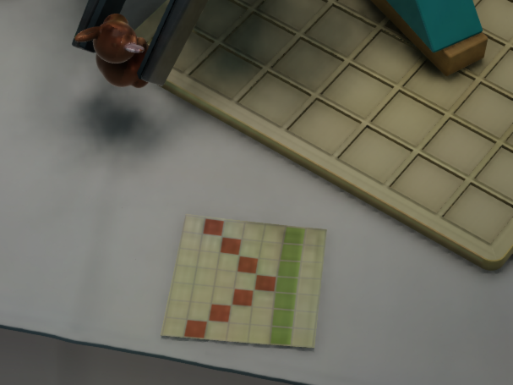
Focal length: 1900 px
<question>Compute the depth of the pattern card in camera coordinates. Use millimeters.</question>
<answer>859 mm</answer>
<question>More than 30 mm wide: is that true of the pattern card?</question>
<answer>Yes</answer>
